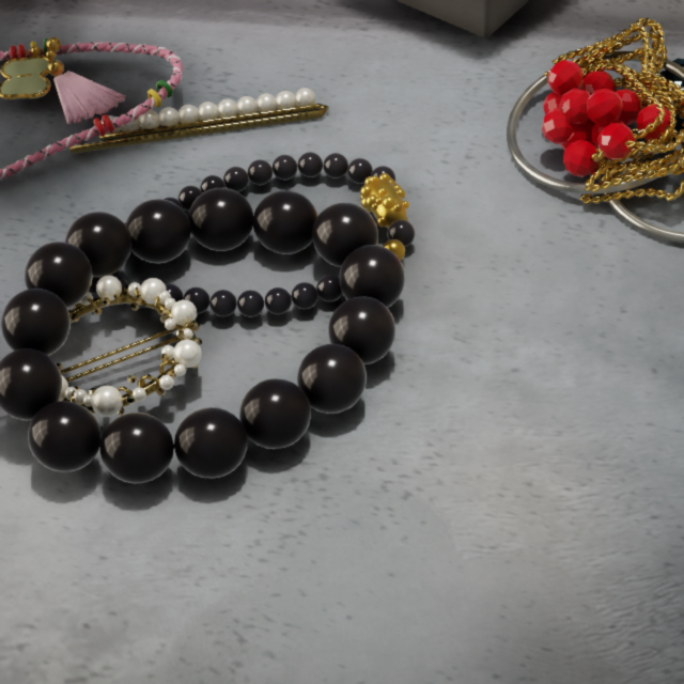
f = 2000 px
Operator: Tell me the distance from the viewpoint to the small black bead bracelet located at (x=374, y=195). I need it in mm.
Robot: approx. 484 mm
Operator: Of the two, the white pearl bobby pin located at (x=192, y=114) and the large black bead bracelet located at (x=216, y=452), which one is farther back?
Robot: the white pearl bobby pin
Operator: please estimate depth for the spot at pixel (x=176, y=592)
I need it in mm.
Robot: approx. 414 mm
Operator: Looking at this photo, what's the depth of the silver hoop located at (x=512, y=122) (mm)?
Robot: approx. 510 mm
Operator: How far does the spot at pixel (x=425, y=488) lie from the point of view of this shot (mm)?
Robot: approx. 432 mm
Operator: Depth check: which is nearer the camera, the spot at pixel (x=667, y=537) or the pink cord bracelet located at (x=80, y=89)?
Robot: the spot at pixel (x=667, y=537)
